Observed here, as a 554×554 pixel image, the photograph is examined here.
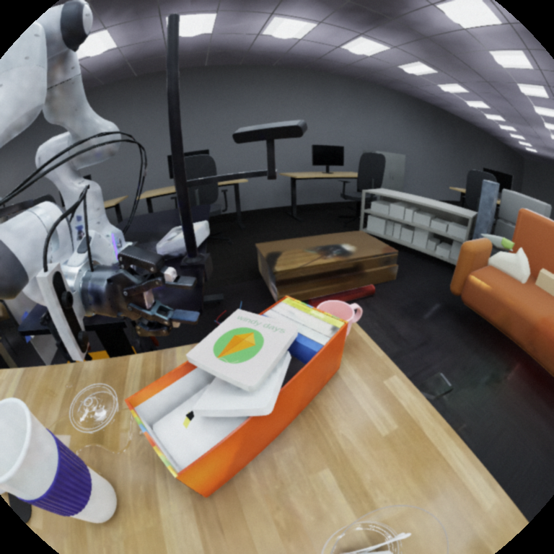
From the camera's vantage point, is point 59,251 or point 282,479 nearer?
point 282,479

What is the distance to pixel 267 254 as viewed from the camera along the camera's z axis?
1897mm

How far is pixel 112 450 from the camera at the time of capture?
21.1 centimetres

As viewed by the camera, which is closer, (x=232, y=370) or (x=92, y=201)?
(x=232, y=370)

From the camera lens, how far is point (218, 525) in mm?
151

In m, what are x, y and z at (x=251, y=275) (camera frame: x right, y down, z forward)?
(-0.229, -0.010, 2.160)

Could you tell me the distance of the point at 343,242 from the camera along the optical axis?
209.2 centimetres

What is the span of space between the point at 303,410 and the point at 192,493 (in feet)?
0.59

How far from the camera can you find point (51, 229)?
0.628ft

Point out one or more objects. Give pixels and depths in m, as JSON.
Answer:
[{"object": "orange box", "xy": [216, 465], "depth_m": 0.174}, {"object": "white board book", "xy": [247, 367], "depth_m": 0.229}, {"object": "clear lid", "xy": [102, 409], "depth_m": 0.251}, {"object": "white cup", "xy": [77, 466], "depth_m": 0.123}]

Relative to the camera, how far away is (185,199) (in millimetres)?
610

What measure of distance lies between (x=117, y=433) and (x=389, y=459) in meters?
0.36

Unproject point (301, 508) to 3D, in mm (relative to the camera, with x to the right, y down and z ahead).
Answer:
(25, 243, 172)

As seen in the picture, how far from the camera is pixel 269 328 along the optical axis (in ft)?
0.93

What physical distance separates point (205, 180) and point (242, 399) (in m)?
0.59

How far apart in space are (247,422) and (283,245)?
1.90 m

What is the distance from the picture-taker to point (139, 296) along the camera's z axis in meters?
0.29

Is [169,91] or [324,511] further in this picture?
[169,91]
